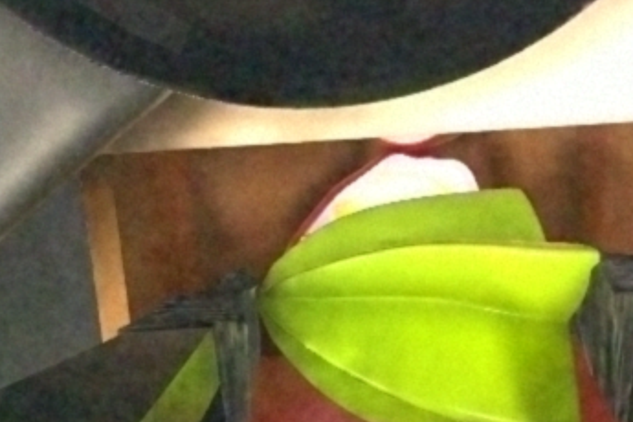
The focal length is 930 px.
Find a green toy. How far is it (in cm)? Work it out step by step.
Position in the image: (421, 333)
Edges: (258, 292), (568, 325)
Span in pixels = sqrt((568 - 258)^2 + (325 - 292)^2) = 312 px
Actual span: about 4.8 cm
Distance = focal length * actual span / span in pixels = 930 * 4.8 / 312 = 14.3 cm
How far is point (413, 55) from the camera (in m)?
0.108
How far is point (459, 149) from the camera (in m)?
0.242
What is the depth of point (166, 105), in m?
0.146
